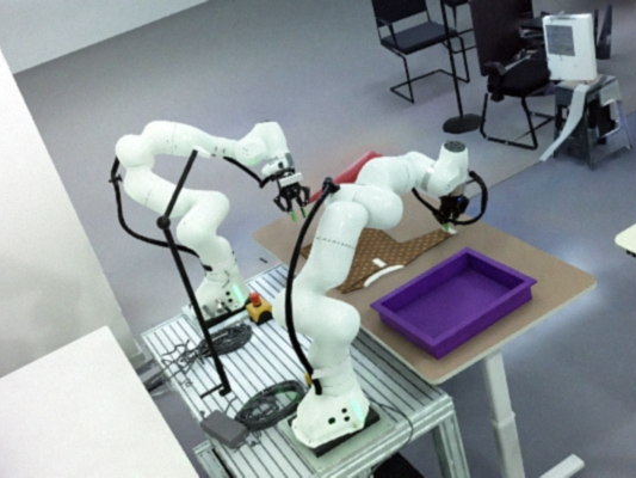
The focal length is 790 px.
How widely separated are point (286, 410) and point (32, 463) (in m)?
0.780

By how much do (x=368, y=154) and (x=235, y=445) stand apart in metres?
1.820

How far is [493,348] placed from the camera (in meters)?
2.133

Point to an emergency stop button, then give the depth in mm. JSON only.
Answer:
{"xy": [264, 308], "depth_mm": 2726}

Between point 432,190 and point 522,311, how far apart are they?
17.78 inches

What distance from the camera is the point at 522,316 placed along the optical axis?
2204mm

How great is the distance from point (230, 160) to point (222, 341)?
0.649m

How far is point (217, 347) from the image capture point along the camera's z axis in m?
2.611

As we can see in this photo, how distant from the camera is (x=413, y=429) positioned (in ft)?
6.921

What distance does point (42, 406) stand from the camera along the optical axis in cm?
259.5

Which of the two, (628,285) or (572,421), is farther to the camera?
(628,285)

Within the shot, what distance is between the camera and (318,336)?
1.988m

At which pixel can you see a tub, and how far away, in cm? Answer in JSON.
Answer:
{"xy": [440, 313], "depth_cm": 230.1}

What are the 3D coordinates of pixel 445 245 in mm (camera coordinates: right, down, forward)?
(421, 22, 2618)

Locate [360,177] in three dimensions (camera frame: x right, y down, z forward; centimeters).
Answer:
(11.7, -16.7, 215.8)

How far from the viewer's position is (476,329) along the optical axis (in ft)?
7.139

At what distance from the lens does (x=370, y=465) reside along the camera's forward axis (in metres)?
2.124

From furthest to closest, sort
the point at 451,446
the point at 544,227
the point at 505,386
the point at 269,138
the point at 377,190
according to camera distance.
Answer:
the point at 544,227, the point at 269,138, the point at 505,386, the point at 451,446, the point at 377,190

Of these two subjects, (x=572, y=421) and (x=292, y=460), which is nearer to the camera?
(x=292, y=460)
